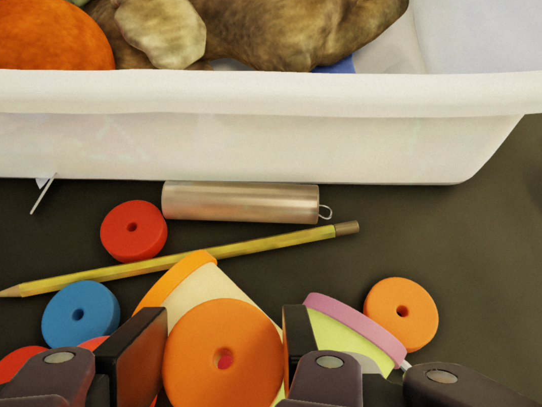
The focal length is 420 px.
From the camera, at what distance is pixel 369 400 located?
0.074 metres

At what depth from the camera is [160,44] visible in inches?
9.55

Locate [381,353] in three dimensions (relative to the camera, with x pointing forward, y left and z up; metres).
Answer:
(0.164, -0.043, -0.058)

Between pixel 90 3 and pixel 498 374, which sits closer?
pixel 498 374

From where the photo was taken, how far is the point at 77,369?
0.073m

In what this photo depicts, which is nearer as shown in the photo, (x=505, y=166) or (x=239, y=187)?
(x=239, y=187)

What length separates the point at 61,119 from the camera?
194 mm

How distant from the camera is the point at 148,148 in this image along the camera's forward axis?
21.5cm

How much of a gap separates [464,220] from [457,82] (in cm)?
10.6

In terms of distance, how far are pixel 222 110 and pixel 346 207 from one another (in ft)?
0.362

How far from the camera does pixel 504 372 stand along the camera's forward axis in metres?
0.199

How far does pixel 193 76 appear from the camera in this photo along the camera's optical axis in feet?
0.535

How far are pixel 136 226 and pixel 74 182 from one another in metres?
0.058

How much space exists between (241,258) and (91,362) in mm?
153

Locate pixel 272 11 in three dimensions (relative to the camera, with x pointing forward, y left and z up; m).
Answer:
(0.239, -0.001, 0.109)

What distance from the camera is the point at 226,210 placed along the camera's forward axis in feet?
0.743

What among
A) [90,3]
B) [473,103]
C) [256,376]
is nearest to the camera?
[256,376]
